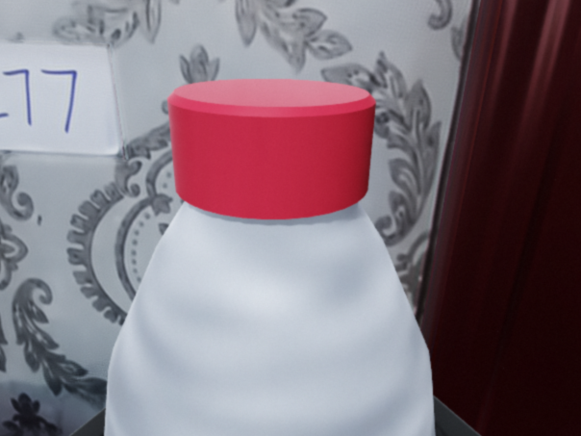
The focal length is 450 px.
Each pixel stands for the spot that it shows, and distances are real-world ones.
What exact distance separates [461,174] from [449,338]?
0.13m

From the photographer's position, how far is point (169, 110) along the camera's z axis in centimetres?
6.1

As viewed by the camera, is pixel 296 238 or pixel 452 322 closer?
pixel 296 238

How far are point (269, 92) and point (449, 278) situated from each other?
0.973 feet

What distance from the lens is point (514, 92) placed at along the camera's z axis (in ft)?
0.91

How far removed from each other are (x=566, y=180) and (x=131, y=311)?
1.020ft

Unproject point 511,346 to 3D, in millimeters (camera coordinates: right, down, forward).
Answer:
(172, 100, 349)

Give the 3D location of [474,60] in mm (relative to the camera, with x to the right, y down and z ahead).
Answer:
(119, -102, 291)

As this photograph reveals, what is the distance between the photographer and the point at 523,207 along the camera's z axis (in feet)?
0.98

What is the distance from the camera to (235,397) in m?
0.06

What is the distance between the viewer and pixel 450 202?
1.056 feet

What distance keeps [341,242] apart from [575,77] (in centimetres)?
28.2

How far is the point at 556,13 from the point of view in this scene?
0.26 meters

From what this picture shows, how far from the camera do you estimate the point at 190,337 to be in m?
0.06

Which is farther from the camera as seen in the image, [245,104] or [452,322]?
[452,322]

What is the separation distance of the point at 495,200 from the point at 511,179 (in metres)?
0.02

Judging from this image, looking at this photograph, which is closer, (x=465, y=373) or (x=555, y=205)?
(x=555, y=205)

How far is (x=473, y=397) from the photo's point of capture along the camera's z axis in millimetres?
360

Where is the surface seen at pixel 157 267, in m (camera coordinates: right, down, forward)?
(-0.020, 0.007, 0.068)

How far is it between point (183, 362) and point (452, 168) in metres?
0.30

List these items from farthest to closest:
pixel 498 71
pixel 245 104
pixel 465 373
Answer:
pixel 465 373 > pixel 498 71 > pixel 245 104

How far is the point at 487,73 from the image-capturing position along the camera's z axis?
10.86 inches

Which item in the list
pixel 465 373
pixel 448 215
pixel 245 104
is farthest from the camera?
pixel 465 373
